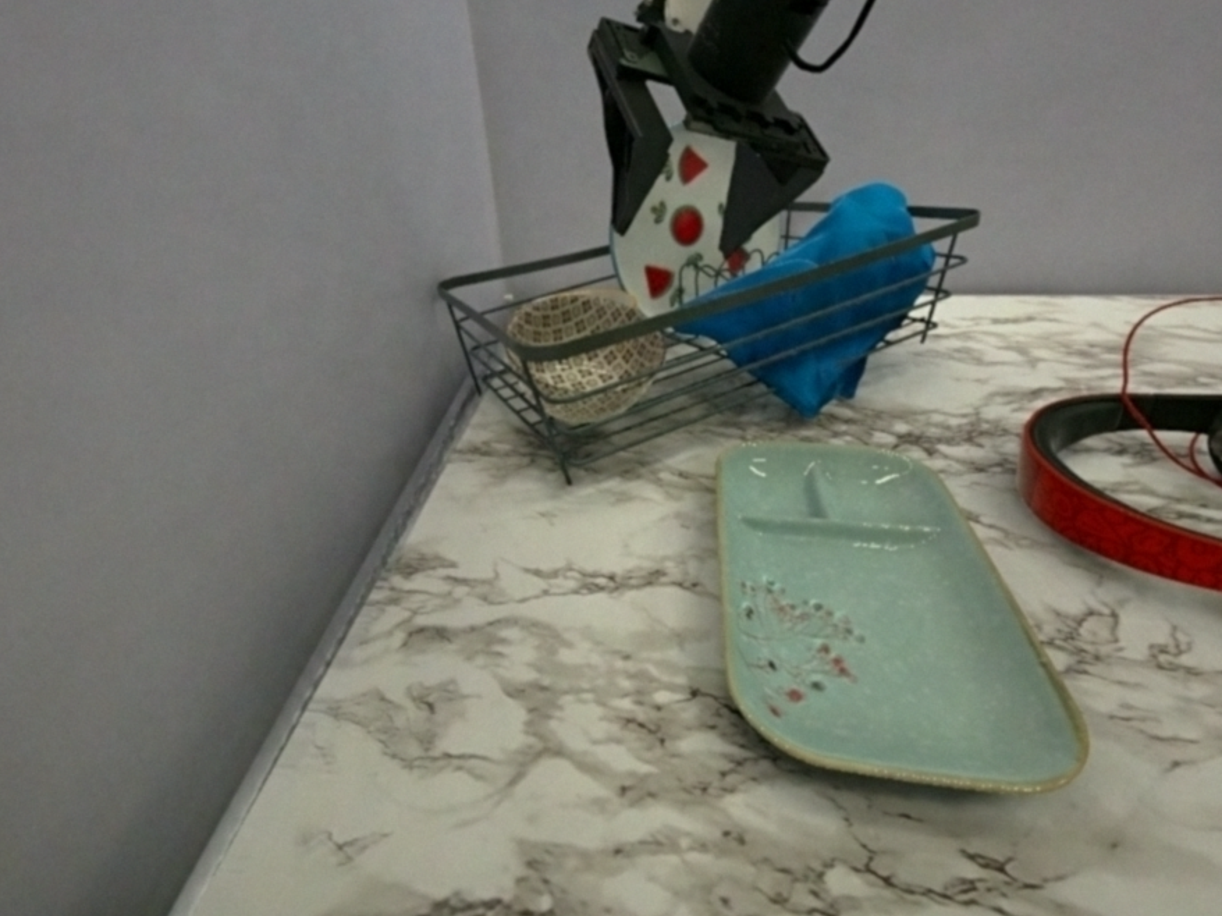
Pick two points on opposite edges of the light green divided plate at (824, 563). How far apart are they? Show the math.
Real span ≈ 13.7 cm
Edge pixels: (722, 617), (1025, 617)
Span in pixels = 1025 - 722 = 303 px
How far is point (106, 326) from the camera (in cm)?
21.6
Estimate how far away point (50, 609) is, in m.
0.20
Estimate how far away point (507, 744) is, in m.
0.25
